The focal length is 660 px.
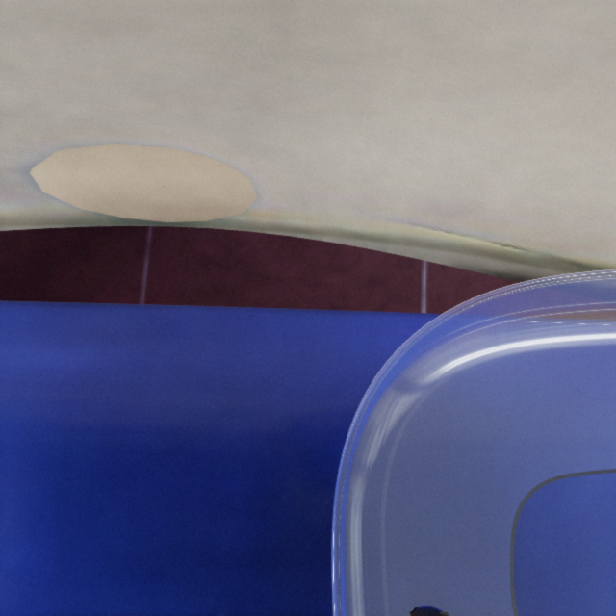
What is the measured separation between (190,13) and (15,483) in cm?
9.1

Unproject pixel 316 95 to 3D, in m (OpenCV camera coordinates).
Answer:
(0.001, -0.029, 0.090)

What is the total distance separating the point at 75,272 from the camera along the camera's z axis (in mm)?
944

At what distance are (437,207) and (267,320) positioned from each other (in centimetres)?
4.0

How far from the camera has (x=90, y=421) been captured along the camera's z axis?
0.123 m

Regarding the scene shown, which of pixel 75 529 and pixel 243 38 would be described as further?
pixel 75 529

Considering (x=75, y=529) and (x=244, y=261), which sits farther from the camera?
(x=244, y=261)

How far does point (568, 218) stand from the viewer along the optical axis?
0.388 ft

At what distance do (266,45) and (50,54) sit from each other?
0.029 meters

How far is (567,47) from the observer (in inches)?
2.64

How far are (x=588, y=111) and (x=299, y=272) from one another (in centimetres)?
85.6

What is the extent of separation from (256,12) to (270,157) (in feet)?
0.170

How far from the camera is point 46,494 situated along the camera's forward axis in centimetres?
12.0

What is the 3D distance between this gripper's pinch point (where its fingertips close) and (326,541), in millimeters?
24

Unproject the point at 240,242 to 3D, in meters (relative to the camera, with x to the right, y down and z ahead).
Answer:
(-0.098, -0.095, 0.947)

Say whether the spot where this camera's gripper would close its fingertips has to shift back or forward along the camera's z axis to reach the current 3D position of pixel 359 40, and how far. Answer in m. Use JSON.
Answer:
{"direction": "back", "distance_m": 0.022}

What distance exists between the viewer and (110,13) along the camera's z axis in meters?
0.071

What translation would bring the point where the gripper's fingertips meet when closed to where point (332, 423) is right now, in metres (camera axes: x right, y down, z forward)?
(0.002, -0.026, 0.027)

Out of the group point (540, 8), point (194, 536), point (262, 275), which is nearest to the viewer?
point (540, 8)

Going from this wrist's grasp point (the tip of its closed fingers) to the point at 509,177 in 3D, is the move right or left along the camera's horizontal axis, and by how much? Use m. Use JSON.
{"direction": "right", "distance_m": 0.031}

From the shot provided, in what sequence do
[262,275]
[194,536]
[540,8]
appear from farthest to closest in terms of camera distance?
1. [262,275]
2. [194,536]
3. [540,8]

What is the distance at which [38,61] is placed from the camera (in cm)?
8.5

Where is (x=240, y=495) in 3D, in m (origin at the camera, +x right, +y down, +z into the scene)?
(-0.012, 0.034, 0.119)

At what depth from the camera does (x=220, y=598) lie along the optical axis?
115 mm

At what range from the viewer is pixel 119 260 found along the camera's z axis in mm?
947

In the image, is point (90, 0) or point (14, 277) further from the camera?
point (14, 277)
